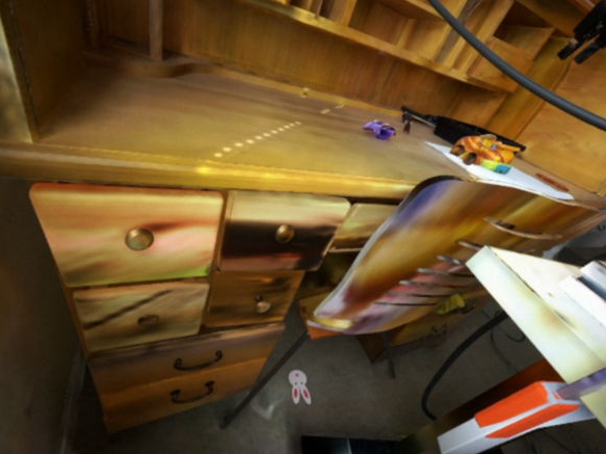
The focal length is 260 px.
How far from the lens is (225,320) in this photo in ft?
1.564

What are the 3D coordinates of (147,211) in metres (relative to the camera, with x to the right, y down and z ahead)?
(-0.163, -0.016, 0.255)

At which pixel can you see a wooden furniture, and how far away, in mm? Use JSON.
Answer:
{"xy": [403, 287], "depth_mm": 495}

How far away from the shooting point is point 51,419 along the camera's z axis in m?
0.474

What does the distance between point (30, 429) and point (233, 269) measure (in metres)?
0.453

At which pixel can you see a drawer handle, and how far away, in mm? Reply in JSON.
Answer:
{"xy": [201, 383], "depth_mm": 584}

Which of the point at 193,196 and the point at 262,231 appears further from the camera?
the point at 262,231

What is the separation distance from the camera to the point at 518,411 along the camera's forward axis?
235 mm

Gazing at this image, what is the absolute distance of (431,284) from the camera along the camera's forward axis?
0.523 m

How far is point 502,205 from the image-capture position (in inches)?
13.48

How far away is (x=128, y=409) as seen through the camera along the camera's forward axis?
0.529 meters

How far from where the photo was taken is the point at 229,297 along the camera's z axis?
1.440 feet

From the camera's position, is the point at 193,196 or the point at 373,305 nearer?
the point at 193,196

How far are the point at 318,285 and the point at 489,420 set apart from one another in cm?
40.6

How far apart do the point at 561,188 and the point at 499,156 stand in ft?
0.956

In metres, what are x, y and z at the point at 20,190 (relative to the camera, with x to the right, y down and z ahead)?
(-0.459, -0.058, 0.377)

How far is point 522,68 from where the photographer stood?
835 mm

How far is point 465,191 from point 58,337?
803 millimetres

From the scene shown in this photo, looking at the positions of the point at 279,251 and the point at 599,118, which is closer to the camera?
the point at 599,118
